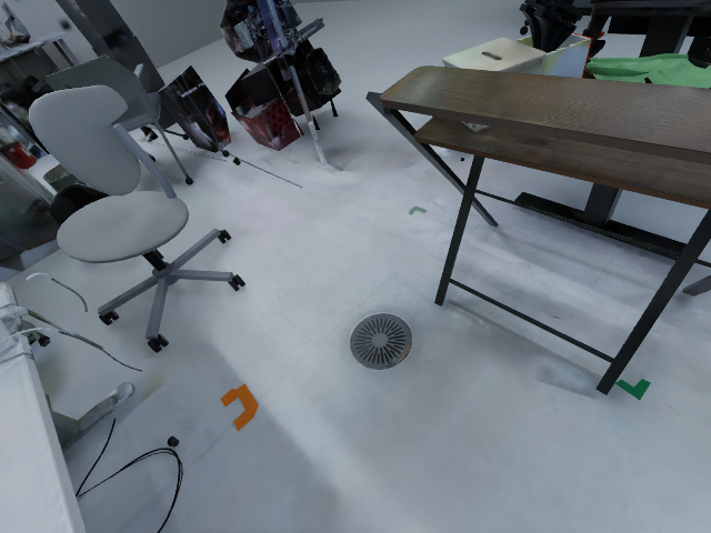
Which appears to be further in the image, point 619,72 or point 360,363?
point 360,363

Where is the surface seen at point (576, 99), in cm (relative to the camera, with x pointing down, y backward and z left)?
(-24.3, -49.7, -32.0)

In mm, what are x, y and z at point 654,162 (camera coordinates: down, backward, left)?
(-169, -557, -487)

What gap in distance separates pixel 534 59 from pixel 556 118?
0.268m

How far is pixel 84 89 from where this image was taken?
1111mm

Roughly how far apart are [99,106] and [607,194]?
1.773 metres

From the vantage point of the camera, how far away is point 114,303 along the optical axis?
62.08 inches

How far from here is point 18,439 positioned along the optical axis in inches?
23.38

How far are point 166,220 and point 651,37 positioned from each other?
159.2 centimetres

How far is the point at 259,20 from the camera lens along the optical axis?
5.347 feet

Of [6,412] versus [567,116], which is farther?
[6,412]

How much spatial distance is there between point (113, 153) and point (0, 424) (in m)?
0.912

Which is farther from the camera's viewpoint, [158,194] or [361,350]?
[158,194]

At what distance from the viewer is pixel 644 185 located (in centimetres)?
53.0

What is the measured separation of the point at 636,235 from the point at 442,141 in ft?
3.248

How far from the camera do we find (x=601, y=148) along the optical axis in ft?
1.996

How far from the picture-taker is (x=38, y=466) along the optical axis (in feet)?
1.806

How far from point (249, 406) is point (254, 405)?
21 mm

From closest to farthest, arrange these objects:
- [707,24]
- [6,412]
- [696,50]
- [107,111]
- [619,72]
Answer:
[6,412] < [619,72] < [707,24] < [107,111] < [696,50]

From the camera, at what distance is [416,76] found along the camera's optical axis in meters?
0.673

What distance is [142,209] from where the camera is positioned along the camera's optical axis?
4.557 feet

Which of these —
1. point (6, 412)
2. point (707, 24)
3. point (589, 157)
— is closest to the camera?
point (589, 157)

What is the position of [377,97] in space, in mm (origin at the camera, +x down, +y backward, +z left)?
(-326, -659, -42)
